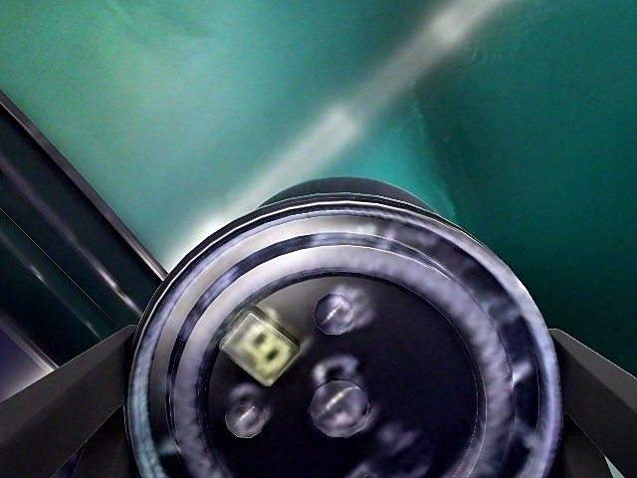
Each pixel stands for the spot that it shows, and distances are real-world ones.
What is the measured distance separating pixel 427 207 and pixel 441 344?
2.33 inches

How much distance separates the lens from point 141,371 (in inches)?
4.05

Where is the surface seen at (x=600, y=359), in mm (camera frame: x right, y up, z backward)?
(42, -18, -93)

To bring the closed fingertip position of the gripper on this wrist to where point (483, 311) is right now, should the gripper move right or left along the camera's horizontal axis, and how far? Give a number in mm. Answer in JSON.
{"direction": "right", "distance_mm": 22}

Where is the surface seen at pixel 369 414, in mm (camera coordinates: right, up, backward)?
(9, -29, -103)

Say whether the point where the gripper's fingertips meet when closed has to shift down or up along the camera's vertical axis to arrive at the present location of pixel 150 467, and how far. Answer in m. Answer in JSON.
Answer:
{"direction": "down", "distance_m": 0.017}

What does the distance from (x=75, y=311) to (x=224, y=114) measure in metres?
0.125

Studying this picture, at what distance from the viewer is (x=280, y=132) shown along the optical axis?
0.313m

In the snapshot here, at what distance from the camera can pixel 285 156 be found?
0.314m

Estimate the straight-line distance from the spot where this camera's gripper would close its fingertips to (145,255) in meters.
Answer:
0.212

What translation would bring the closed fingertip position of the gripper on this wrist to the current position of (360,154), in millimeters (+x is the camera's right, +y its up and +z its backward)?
(18, 64, -203)

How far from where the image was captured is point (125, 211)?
308 mm

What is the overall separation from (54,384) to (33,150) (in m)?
0.240

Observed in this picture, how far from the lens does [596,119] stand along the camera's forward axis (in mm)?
331

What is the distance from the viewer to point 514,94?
0.325 m

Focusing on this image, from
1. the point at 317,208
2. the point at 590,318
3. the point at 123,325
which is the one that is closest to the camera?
the point at 317,208

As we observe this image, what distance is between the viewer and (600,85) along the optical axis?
1.082 feet

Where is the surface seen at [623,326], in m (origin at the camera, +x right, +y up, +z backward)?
(0.166, -0.047, -0.339)

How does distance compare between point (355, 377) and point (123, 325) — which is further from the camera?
point (123, 325)

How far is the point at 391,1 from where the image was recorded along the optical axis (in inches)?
12.42

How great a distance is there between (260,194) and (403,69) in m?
0.097

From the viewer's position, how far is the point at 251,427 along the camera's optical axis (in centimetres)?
10.4

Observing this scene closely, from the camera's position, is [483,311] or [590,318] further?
[590,318]

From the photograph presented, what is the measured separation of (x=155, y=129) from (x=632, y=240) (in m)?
0.258

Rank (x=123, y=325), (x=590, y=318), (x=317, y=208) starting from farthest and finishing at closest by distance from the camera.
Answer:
1. (x=590, y=318)
2. (x=123, y=325)
3. (x=317, y=208)

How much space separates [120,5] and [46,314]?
163 millimetres

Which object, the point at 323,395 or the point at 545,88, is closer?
the point at 323,395
